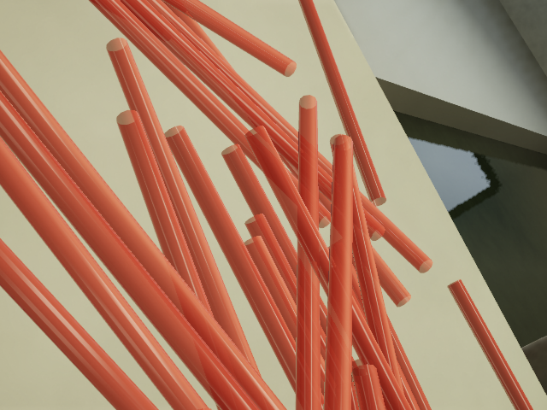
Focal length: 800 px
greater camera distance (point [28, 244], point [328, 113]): Point [328, 113]
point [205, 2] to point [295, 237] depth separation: 0.037 metres
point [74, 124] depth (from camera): 0.180 metres
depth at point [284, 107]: 0.265 metres
